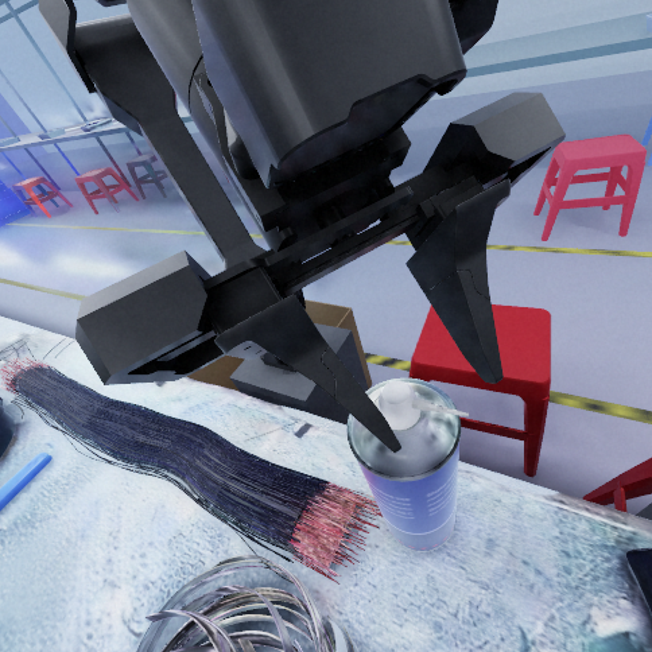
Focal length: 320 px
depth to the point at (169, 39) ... 5.1 inches
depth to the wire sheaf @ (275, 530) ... 12.0 inches
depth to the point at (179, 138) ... 14.4 inches
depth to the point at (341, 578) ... 10.3 inches
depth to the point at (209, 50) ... 3.0 inches
